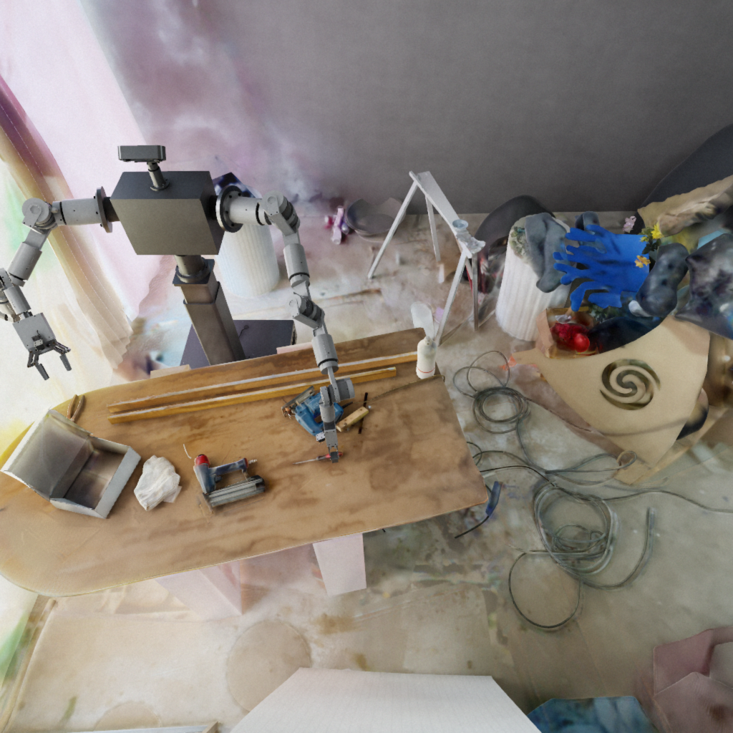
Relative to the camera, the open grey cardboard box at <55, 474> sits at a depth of one hundred ninety-nine centimetres.
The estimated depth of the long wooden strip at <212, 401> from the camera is two hundred twenty-two centimetres.
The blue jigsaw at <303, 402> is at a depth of two hundred nineteen centimetres.
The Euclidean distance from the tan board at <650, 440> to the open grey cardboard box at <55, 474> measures two hundred seventy centimetres.
